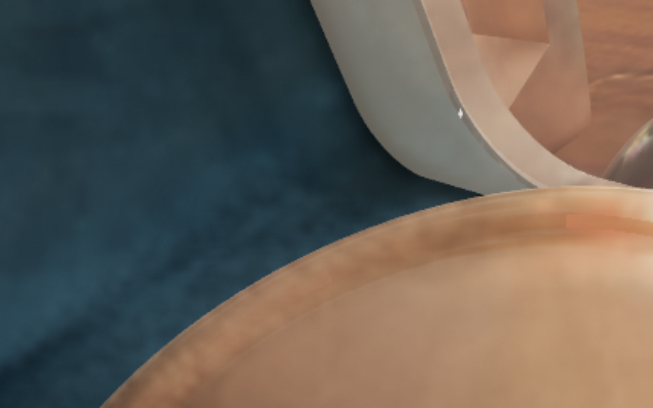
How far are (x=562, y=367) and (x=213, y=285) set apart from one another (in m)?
0.071

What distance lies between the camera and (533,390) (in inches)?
4.79

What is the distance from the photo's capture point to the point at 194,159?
18.1 centimetres

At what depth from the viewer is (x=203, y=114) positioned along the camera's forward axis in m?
0.180

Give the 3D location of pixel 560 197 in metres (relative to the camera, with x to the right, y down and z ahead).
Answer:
(0.028, -0.001, 0.144)

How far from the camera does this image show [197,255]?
182 mm

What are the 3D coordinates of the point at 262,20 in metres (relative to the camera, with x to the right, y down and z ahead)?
(-0.010, -0.028, 0.183)

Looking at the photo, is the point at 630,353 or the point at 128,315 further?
the point at 128,315

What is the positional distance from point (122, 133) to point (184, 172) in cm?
1.2

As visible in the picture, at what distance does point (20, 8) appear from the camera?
0.532 ft

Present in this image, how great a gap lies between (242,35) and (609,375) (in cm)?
8.5

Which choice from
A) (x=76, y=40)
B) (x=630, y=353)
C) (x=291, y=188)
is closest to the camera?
(x=630, y=353)

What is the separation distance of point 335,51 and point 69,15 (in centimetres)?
4.4

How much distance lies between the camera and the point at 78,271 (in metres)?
0.174

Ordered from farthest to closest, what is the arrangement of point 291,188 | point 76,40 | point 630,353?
point 291,188 → point 76,40 → point 630,353

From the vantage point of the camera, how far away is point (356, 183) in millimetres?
191

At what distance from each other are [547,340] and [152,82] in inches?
2.94

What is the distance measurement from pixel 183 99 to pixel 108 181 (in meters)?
0.016

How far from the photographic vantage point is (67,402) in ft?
0.557

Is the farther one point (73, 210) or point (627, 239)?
point (73, 210)

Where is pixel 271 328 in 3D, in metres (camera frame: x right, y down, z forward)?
(-0.007, 0.015, 0.149)

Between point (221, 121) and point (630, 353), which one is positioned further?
point (221, 121)

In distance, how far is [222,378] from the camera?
14.4 centimetres
